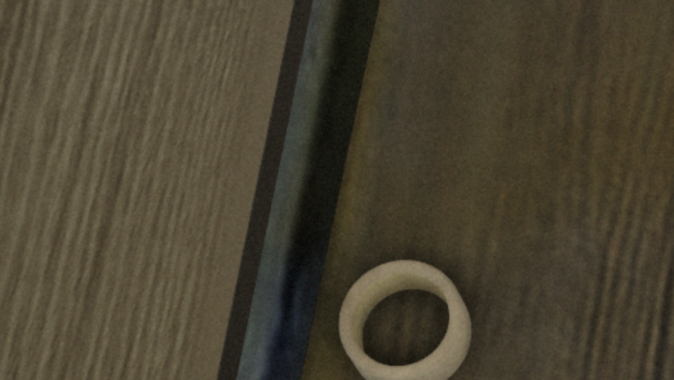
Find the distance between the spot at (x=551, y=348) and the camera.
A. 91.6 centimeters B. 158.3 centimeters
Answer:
A
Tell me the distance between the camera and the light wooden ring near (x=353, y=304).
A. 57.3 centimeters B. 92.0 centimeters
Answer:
B
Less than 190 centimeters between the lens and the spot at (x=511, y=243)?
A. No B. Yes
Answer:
B
